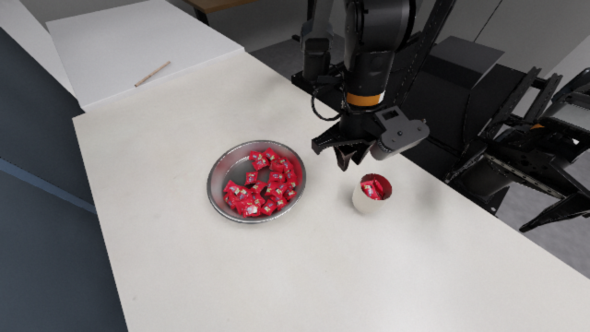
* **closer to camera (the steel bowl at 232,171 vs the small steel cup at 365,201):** the small steel cup
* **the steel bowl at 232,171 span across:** 9.0 inches
